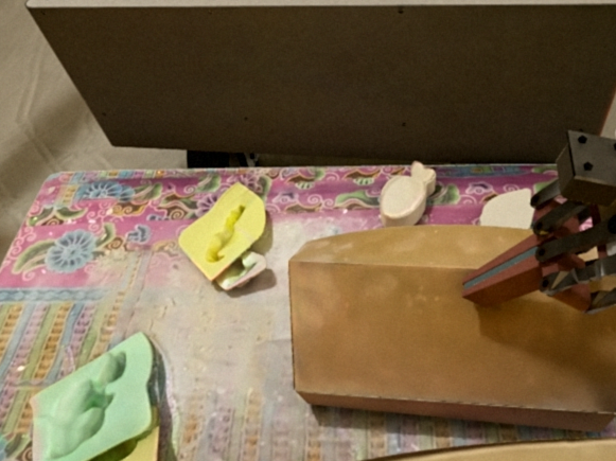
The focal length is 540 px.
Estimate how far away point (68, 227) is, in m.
0.58
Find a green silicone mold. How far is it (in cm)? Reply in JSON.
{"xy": [118, 377], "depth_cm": 45.7}
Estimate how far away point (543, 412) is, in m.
0.37
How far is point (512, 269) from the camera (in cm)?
30.5
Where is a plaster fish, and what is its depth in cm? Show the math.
Location: (411, 200)
Edges: (385, 186), (425, 206)
Span in pixels = sqrt((425 - 385)**2 + (206 - 186)**2) = 45 px
True span ~ 4.3 cm
Depth = focal length * true span / span in pixels = 540 * 4.3 / 45 = 51.6 cm
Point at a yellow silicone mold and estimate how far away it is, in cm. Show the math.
Location: (211, 253)
Edges: (192, 261), (259, 198)
Span in pixels = sqrt((259 - 192)**2 + (261 - 198)**2) = 92 px
True span ~ 9.0 cm
Depth = focal length * true span / span in pixels = 540 * 9.0 / 92 = 52.8 cm
